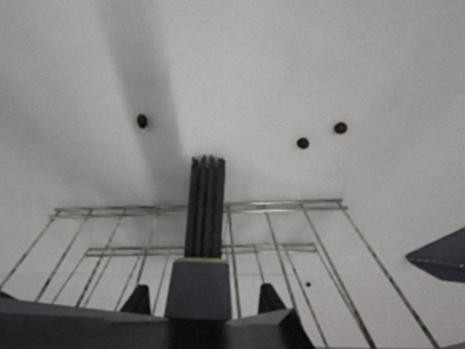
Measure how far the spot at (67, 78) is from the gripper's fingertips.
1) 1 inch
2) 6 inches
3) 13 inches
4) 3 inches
2) 6 inches
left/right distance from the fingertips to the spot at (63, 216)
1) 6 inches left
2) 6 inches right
1) 6 inches left
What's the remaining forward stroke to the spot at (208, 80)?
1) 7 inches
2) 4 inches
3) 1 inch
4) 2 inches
4) 2 inches
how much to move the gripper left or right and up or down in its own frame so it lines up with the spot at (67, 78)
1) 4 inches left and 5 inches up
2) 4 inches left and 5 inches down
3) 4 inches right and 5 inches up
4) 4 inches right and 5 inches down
1) 4 inches left and 5 inches up
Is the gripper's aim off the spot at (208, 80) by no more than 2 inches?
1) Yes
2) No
2) No
